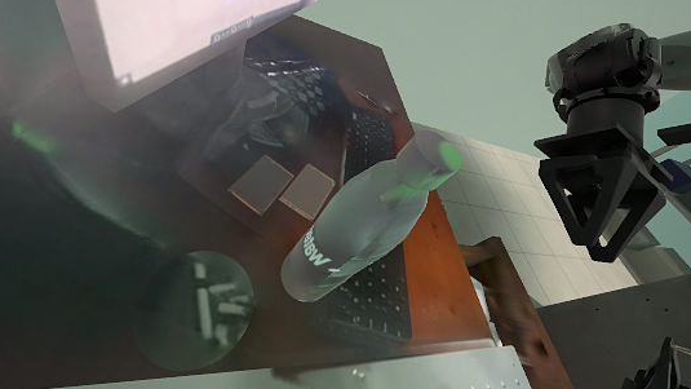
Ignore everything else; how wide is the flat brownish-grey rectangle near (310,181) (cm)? approx. 5.8 cm
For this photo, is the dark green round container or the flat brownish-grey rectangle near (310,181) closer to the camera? the dark green round container
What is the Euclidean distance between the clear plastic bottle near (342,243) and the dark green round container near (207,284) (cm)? approx. 16.0 cm
